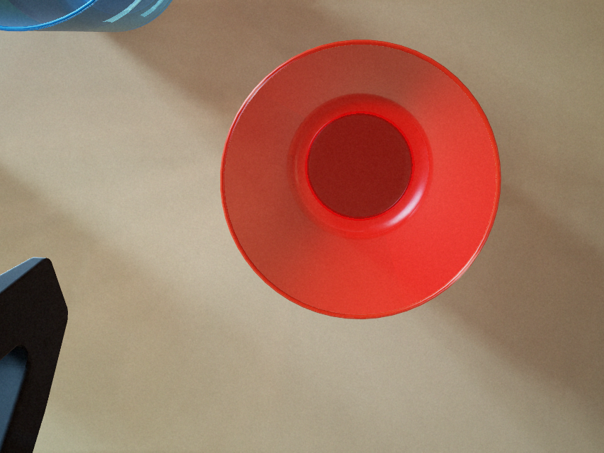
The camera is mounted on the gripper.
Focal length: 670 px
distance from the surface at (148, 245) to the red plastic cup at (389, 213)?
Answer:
roughly 0.101 metres
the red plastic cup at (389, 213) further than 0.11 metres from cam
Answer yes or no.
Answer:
yes
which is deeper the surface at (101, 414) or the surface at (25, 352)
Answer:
The more distant is the surface at (101, 414).
